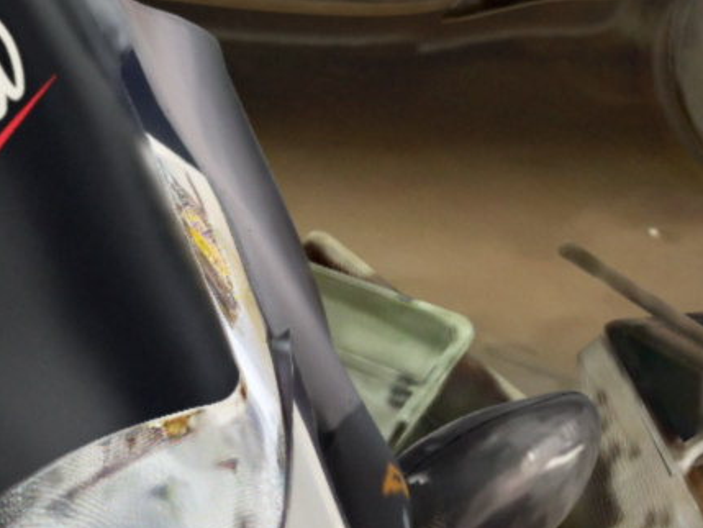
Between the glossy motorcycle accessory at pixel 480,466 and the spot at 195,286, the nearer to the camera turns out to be the spot at 195,286.
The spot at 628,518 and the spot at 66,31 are 171.5 cm apart.
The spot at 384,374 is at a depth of 287.5 cm.
